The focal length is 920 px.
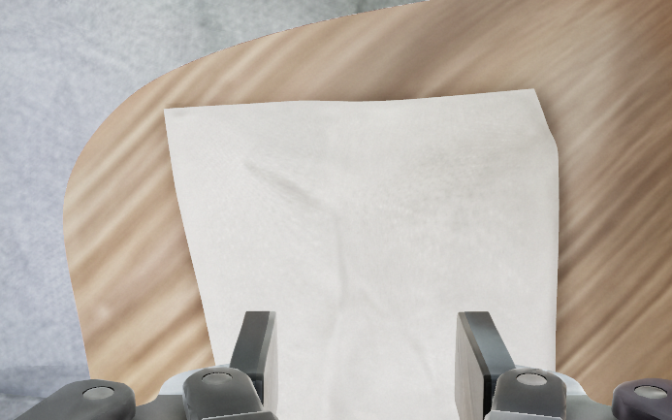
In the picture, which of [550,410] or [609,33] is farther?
[609,33]

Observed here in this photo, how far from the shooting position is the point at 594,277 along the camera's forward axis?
0.322 m

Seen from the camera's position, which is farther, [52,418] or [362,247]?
[362,247]

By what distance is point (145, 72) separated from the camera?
82.2 centimetres

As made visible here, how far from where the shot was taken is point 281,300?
319mm

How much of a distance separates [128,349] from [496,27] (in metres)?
0.181

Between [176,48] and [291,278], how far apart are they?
0.546 metres

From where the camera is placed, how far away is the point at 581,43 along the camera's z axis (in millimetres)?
340

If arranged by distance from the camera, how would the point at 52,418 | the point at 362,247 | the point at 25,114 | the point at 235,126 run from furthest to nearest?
1. the point at 25,114
2. the point at 235,126
3. the point at 362,247
4. the point at 52,418

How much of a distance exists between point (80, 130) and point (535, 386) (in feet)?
2.361

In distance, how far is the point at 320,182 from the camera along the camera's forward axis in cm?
32.9

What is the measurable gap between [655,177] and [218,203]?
0.158 meters

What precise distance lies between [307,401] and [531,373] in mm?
162

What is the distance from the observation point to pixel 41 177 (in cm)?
81.2

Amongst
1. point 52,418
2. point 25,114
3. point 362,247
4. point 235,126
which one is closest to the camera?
point 52,418

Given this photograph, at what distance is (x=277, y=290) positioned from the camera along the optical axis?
320 millimetres

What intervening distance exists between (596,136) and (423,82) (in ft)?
0.217

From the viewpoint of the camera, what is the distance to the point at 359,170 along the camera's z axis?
0.326 metres

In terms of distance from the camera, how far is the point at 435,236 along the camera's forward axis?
0.321 metres

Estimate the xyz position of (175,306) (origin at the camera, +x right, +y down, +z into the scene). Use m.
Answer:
(-0.059, 0.035, 0.335)

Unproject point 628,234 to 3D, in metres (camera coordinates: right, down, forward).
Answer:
(0.104, 0.009, 0.324)

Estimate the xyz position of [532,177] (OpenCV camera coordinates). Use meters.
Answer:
(0.070, -0.012, 0.327)

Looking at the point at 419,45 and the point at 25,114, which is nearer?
the point at 419,45
